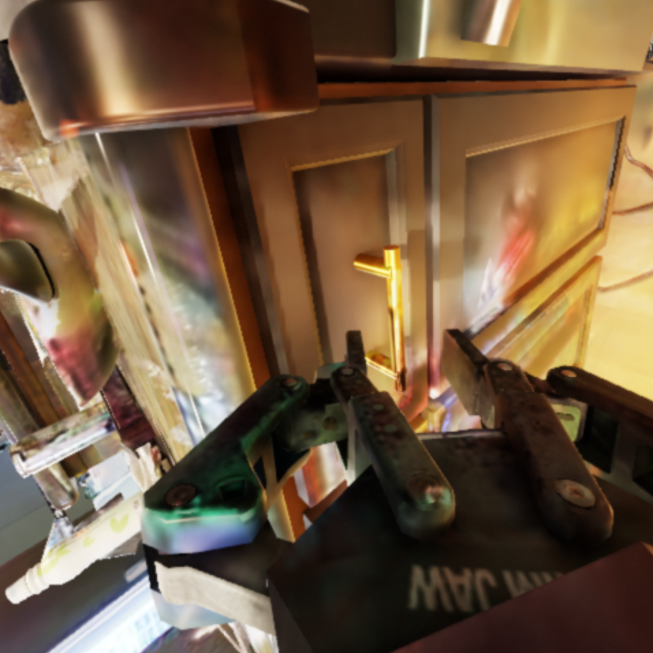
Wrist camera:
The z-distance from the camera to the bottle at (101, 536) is 55.9 cm.
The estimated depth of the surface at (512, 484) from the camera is 7.7 cm.
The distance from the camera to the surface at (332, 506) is 7.7 cm.
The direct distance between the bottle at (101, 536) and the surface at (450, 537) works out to 64.9 cm.
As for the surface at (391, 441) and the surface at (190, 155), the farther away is the surface at (190, 155).
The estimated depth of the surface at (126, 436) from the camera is 38.6 cm.
